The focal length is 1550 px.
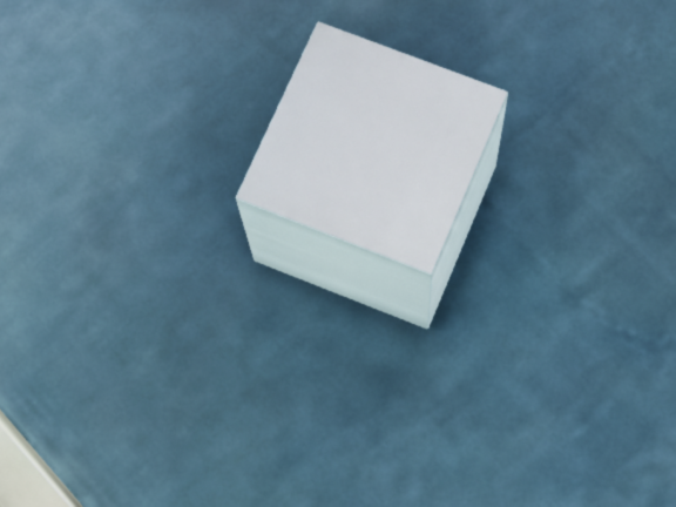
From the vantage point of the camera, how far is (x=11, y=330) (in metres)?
0.574

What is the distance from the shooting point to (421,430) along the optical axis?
1.828 ft

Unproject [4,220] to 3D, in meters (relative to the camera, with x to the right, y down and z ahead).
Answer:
(-0.126, -0.013, 0.587)

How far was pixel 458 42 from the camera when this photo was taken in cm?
60.3

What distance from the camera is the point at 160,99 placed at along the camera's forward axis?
0.600m

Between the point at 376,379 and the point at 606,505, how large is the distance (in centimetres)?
9.3

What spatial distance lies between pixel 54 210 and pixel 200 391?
0.090 metres

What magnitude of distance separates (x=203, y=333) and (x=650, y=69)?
0.199 m

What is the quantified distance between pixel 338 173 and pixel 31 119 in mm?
148

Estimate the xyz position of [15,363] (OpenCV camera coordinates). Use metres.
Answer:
(-0.118, 0.040, 0.570)

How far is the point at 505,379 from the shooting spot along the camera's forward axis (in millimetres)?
562

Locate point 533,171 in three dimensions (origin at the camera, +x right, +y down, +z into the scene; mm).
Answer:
(74, -31, 585)

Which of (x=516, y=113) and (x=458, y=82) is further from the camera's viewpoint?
(x=516, y=113)

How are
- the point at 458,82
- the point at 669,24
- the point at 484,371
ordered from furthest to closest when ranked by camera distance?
the point at 669,24 > the point at 484,371 > the point at 458,82

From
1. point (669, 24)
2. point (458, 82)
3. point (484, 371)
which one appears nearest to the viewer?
point (458, 82)

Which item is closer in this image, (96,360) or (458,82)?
(458,82)

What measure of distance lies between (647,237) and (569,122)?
54 millimetres

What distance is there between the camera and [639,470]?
55.0cm

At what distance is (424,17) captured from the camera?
606 mm

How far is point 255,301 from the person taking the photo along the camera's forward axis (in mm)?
574

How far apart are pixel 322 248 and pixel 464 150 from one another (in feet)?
0.191

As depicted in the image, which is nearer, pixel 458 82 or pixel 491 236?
pixel 458 82

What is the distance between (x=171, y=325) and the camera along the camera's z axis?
1.878ft
